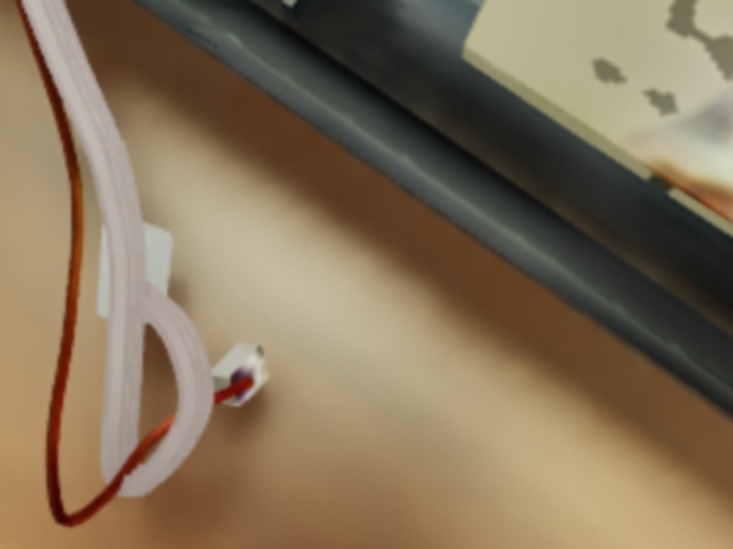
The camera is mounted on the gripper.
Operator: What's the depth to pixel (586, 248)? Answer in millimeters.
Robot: 153
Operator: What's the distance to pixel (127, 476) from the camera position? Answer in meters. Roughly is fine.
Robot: 0.15
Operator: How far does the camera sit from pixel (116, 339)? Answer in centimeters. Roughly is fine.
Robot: 16
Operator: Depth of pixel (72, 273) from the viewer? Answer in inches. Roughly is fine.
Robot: 6
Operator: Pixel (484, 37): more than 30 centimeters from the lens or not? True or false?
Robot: False
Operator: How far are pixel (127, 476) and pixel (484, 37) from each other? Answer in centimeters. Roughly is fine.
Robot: 8
